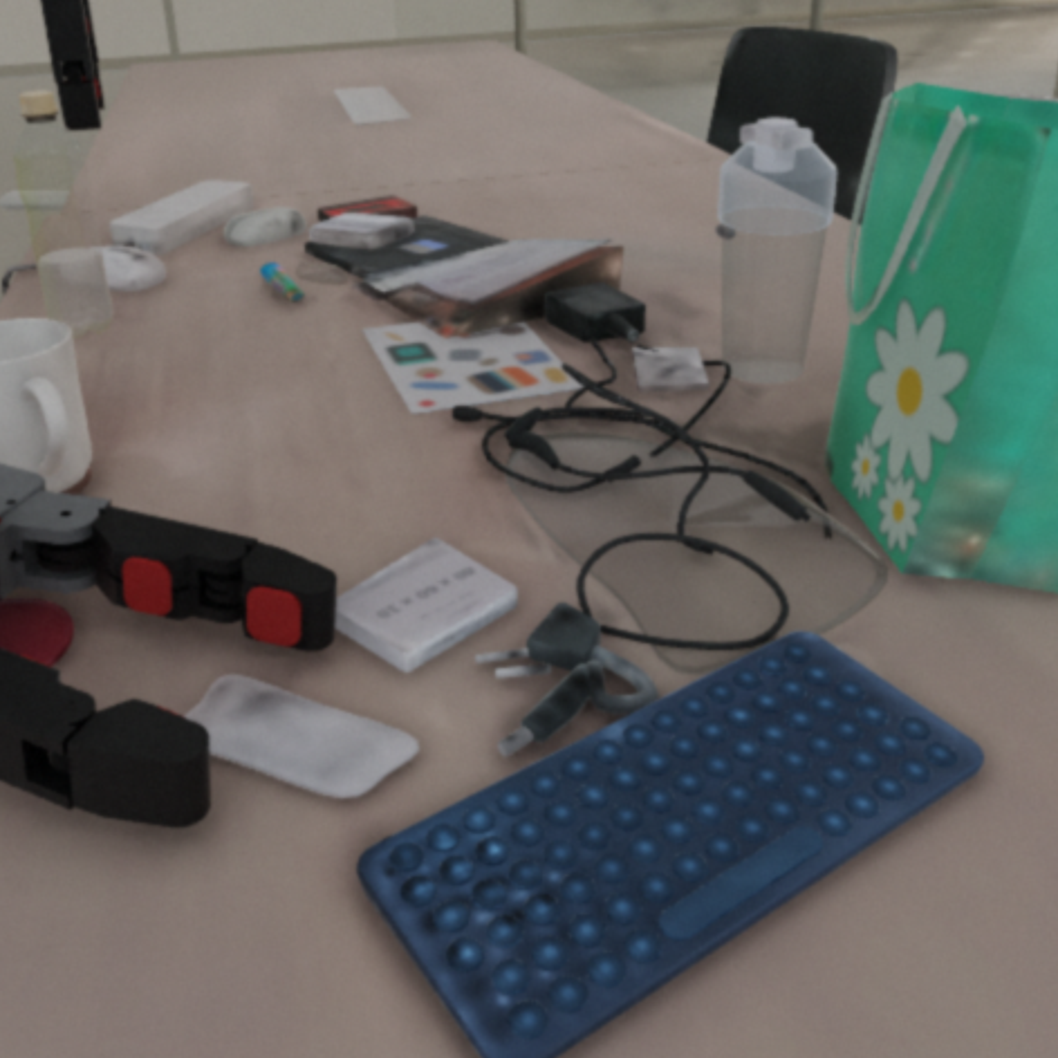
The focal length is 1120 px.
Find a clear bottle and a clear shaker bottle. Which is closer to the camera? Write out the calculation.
Clear bottle: at (70, 240), depth ≈ 102.3 cm
Clear shaker bottle: at (752, 270), depth ≈ 87.5 cm
Depths: 87.5 < 102.3
Closer: clear shaker bottle
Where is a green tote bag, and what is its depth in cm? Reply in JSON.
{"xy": [976, 375], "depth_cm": 60.2}
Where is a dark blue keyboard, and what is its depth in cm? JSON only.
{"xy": [731, 781], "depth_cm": 49.9}
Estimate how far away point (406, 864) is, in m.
0.458
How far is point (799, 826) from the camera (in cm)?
47.6
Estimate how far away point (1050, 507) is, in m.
0.624
